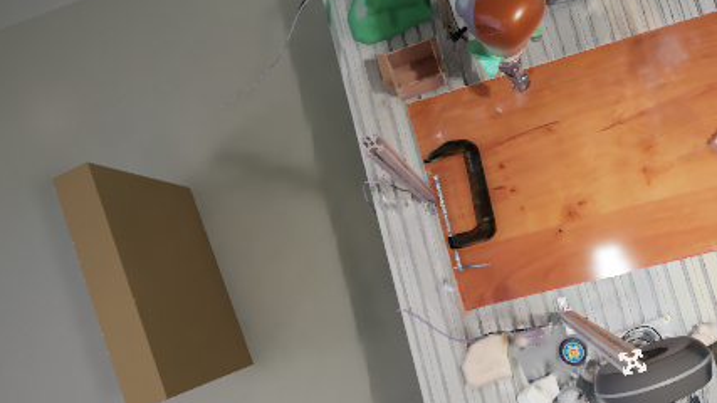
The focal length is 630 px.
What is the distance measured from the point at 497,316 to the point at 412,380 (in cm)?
87.4

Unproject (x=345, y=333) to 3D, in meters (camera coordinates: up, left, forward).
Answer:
(-0.530, 0.054, 2.539)

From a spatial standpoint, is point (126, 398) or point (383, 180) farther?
point (126, 398)

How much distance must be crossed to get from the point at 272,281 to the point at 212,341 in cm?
38.2

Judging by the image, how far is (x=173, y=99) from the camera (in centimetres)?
280.5

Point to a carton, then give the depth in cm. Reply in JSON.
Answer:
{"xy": [405, 74], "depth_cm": 181.6}

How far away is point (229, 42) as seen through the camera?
2.774 m

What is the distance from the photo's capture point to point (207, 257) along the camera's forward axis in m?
2.615

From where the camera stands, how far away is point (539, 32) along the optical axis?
1.281 metres

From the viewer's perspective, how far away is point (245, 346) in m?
2.607

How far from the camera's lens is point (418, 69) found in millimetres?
1809

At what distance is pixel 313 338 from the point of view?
8.418 feet

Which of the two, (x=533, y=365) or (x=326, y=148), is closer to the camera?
(x=533, y=365)

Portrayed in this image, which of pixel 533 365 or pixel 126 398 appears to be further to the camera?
pixel 126 398

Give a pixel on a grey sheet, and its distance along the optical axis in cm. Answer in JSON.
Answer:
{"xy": [548, 356], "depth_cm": 165.9}

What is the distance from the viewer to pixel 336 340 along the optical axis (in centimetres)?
254.4

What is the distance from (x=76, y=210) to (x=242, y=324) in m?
0.865

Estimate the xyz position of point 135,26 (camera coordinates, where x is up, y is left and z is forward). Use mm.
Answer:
(787, 1002, 2883)

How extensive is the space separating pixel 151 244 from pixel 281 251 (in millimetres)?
569
